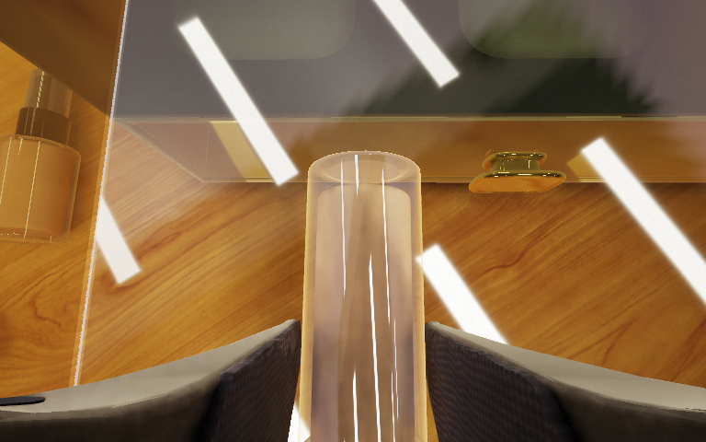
[request] distance camera the spot at (448, 429)
[reply] Approximately 7.6 cm
[request] What is the distance between the camera and the beige concealer tube located at (359, 338)?
[reply] Approximately 8.0 cm
[request] Depth estimate for the spot at (197, 424), please.
[reply] Approximately 3.7 cm
[request] Depth to the spot at (285, 358), please.
[reply] Approximately 7.7 cm
[request] The spot at (467, 382) further away than the spot at (78, 440)? (yes/no)
[reply] Yes
[request] Is the spot at (658, 383) less than 1.7 cm out from the lens? (yes/no)
[reply] No
[request] What is the distance between the camera and the spot at (491, 435)?
[reply] Approximately 5.3 cm
